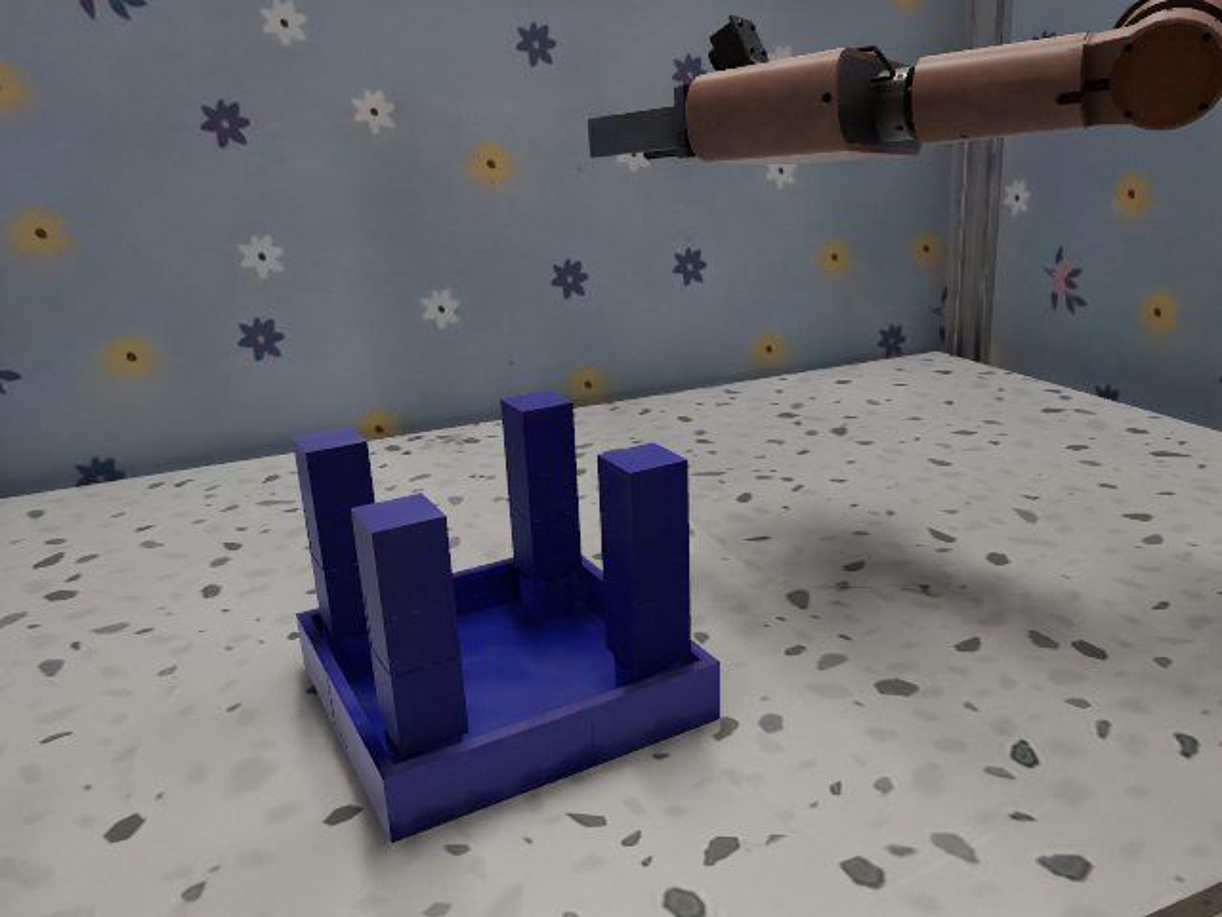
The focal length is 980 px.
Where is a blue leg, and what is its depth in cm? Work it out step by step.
Location: (392, 581)
Edge pixels: (396, 498), (430, 744)
Size in pixels = √((430 - 396)² + (744 - 498)²) = 248 px
Real size ≈ 10.4 cm
Distance from the camera = focal length × real size / size in pixels = 980 × 10.4 / 248 = 41.1 cm
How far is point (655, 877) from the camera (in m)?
0.38
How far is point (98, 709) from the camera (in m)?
0.50
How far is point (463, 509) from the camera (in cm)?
73.9
